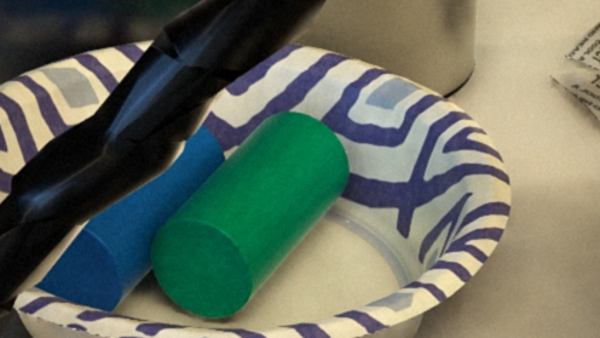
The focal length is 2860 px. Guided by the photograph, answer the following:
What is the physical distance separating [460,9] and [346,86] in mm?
62

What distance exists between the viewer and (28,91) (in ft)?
2.510

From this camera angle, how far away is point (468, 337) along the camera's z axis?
0.734m

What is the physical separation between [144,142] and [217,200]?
423 millimetres

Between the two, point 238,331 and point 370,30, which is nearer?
point 238,331

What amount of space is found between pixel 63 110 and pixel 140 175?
465 mm

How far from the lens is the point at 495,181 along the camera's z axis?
72.8 cm

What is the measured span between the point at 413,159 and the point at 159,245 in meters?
0.076

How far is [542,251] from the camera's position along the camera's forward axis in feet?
2.521

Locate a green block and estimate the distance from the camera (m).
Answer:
(289, 152), 0.751 m

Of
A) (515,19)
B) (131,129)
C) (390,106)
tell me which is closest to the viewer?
(131,129)

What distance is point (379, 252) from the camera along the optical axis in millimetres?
765

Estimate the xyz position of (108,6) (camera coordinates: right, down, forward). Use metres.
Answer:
(-0.052, -0.044, 0.782)

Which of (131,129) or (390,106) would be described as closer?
(131,129)

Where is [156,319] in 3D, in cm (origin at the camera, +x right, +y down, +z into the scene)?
(-3.7, 3.9, 73.7)

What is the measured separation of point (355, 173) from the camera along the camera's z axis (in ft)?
2.546

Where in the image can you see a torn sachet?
[594,51]

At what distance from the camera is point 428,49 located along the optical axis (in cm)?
82.1

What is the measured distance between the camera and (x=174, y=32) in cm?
30.3
